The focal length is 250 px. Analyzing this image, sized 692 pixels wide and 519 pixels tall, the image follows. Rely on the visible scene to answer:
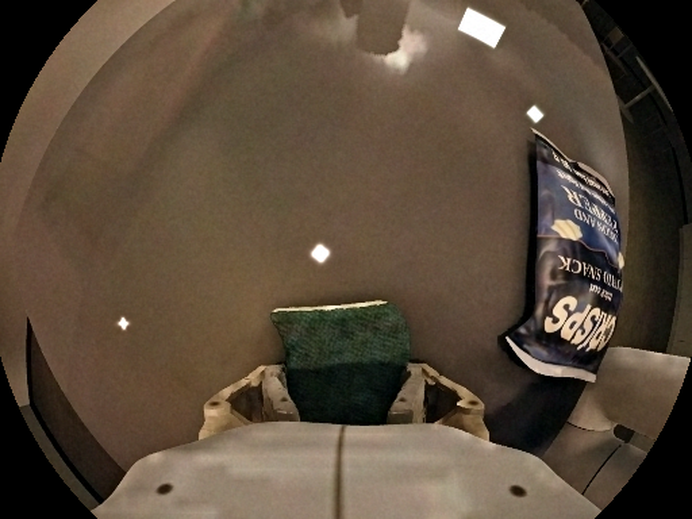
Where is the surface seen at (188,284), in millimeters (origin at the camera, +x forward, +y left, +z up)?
(162, 120, -19)

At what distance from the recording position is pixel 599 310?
0.409ft

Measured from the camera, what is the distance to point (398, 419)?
6.7cm

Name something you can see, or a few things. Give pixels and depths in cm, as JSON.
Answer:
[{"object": "blue potato chips bag", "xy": [545, 343], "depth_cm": 13.6}]

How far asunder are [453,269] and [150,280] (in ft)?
0.787

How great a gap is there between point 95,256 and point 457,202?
0.348 meters

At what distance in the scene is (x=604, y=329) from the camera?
12.7 cm

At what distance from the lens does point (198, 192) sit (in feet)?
0.556

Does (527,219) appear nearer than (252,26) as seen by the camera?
Yes

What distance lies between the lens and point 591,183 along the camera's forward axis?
150 mm

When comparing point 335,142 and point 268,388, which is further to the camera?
point 335,142

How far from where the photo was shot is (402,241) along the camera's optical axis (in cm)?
16.6

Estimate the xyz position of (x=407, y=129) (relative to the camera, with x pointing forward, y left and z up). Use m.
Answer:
(0.176, -0.049, 0.105)

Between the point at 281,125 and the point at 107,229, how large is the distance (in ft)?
0.673

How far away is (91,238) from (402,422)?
1.047ft

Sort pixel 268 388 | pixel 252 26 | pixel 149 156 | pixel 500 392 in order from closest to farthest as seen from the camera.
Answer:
pixel 268 388, pixel 500 392, pixel 149 156, pixel 252 26

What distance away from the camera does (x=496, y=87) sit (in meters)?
0.185

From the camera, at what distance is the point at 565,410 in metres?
0.150
